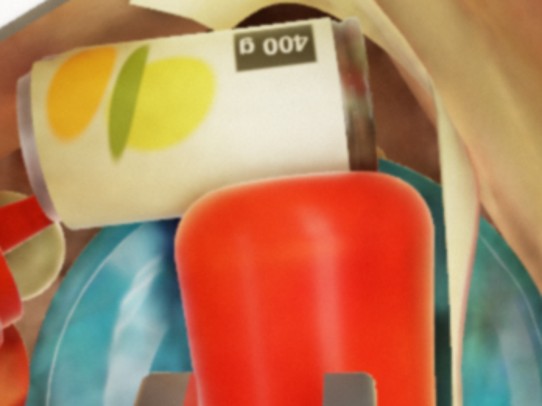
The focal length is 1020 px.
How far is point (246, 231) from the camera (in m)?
0.149
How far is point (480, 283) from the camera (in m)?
0.188
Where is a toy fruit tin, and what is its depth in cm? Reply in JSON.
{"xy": [176, 148], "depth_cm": 16.1}
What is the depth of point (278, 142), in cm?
16.2
